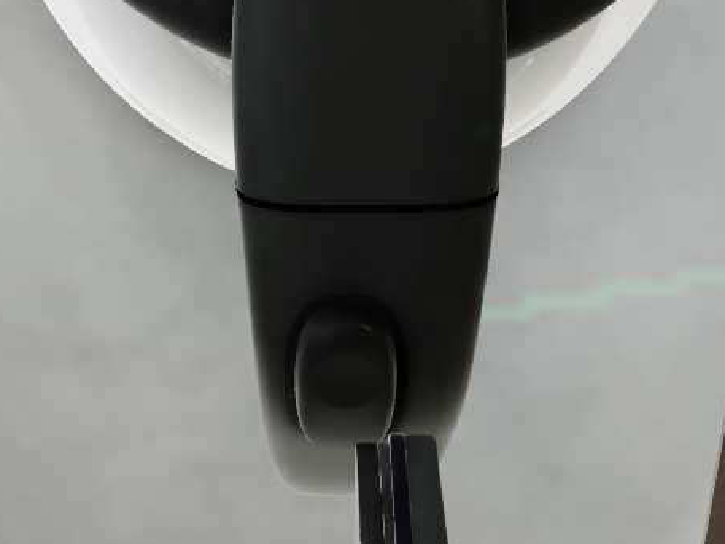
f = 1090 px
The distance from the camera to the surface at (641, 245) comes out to 338 millimeters.
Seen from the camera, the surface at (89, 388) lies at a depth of 337 millimeters.
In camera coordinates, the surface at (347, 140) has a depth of 141 millimeters.
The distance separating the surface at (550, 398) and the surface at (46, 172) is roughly 170 millimeters.
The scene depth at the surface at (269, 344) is 157 millimeters.
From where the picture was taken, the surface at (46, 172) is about 329 millimeters away.
